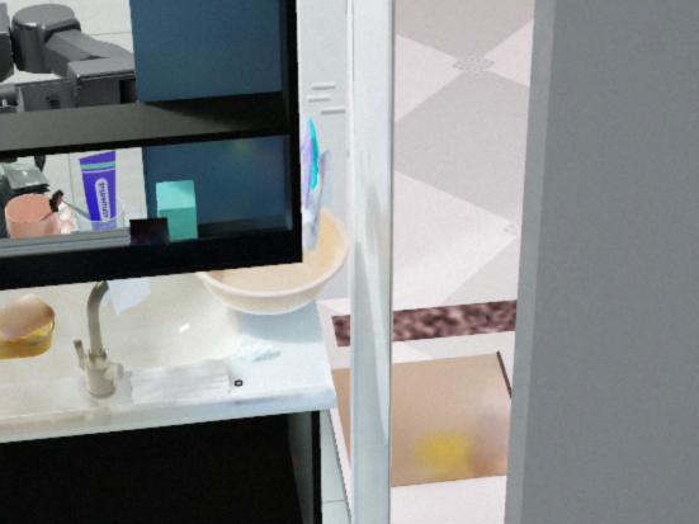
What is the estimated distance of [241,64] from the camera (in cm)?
318.8

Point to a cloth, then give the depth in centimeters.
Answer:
[146, 383], 352.6 centimeters

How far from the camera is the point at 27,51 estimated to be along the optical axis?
387.5 centimetres

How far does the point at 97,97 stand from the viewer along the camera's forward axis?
11.737 ft

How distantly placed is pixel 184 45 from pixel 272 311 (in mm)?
671

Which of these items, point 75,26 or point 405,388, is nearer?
point 75,26

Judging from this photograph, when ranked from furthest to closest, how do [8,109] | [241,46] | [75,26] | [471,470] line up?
1. [471,470]
2. [75,26]
3. [8,109]
4. [241,46]

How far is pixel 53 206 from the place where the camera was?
10.461ft

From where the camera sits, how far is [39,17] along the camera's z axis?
3874 millimetres

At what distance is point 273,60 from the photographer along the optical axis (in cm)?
319.4

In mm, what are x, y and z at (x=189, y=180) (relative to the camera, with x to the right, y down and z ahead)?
(-263, -133, 3277)

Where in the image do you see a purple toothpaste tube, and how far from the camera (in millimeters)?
(97, 178), 3198 millimeters

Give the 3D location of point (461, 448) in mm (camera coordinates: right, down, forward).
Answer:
(257, 429, 4584)

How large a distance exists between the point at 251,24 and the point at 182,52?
11.9 centimetres

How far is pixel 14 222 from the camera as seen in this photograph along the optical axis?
3220 millimetres

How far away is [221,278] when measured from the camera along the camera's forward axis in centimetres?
376.9

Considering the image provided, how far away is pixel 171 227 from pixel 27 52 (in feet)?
2.51

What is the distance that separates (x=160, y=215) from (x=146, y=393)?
15.94 inches

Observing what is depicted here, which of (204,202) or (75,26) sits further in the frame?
(75,26)

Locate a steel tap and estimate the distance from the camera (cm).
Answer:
[98, 364], 346.9 cm

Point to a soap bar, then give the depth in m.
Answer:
(1, 320), 3.348 m
